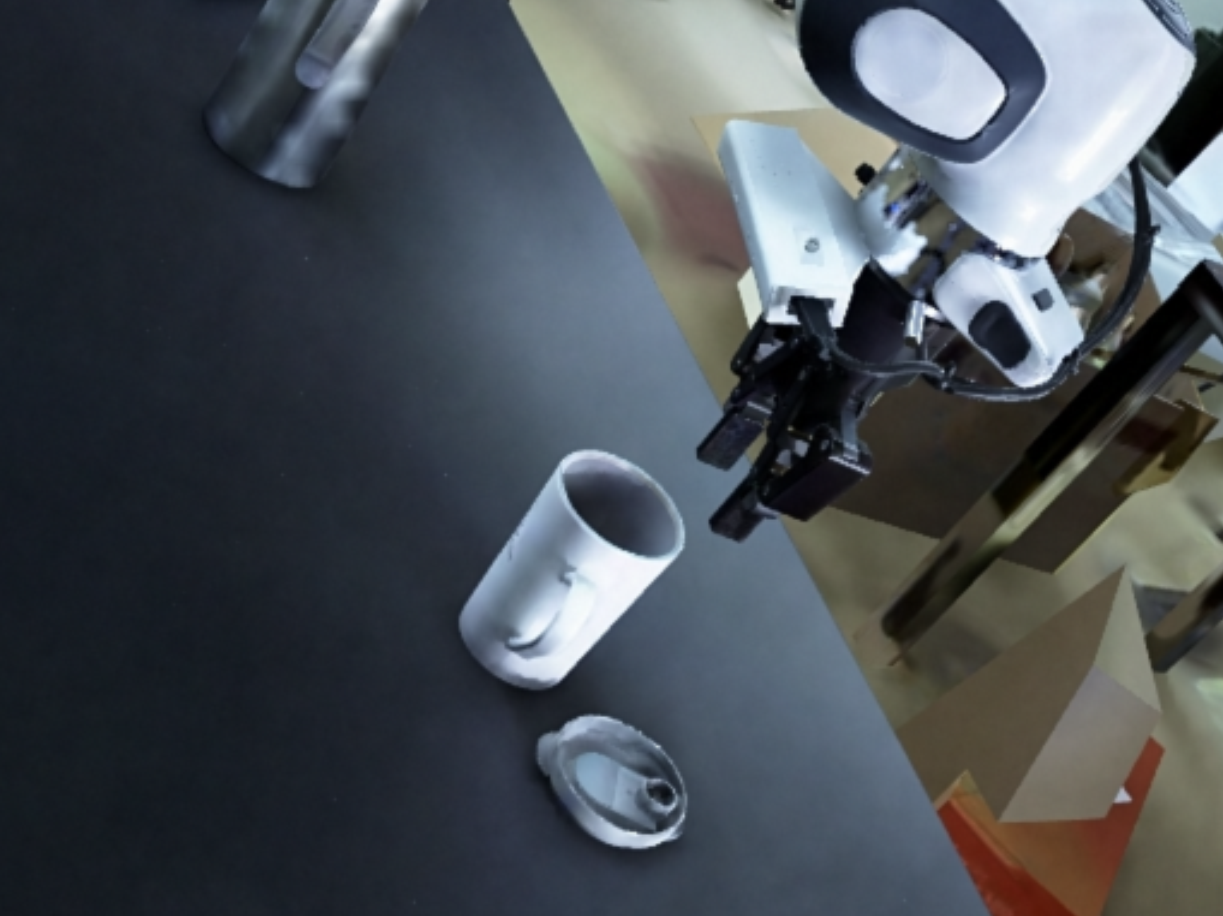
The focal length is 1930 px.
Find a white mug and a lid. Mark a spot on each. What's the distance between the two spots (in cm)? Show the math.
White mug: at (527, 602), depth ≈ 110.0 cm
Lid: at (642, 787), depth ≈ 111.4 cm
Difference across the image ≈ 12.5 cm
Depth difference = 111.4 - 110.0 = 1.4 cm
Total distance = sqrt(difference across the image^2 + depth difference^2) = sqrt(12.5^2 + 1.4^2) = 12.6 cm
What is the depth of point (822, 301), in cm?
86.6
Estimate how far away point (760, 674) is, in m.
1.301
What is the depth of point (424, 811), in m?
1.020
